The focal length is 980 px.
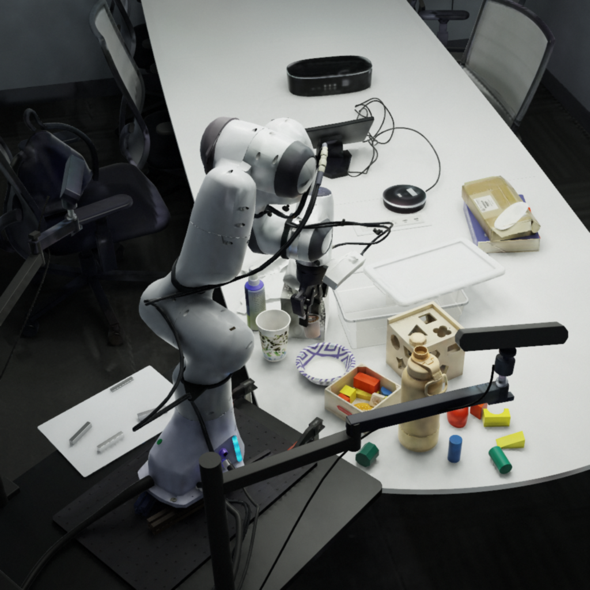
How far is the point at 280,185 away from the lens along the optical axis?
1.70 m

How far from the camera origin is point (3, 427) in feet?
10.89

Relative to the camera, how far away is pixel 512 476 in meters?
2.17

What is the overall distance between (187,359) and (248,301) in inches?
31.24

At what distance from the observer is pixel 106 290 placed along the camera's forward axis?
3918mm

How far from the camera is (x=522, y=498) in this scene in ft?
9.87

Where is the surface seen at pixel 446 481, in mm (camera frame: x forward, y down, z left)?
(2160, 414, -335)

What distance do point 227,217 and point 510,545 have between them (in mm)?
1662

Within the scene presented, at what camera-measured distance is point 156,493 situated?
6.211ft

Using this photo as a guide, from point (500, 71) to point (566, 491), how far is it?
1634 millimetres

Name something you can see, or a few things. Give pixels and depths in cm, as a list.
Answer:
- white plastic lid (405, 287): 252.1 cm
- textbook (516, 244): 283.0 cm
- cardboard box (492, 192): 294.0 cm
- black oval container (338, 75): 364.4 cm
- chair (121, 218): 351.1 cm

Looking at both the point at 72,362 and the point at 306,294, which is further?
the point at 72,362

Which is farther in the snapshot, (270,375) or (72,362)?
(72,362)

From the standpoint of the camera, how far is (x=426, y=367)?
6.886 ft

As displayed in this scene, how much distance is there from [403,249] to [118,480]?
1231 mm

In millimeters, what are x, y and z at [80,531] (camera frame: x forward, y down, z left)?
(1876, 455, 413)

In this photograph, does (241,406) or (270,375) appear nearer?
(241,406)

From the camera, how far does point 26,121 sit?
10.794ft
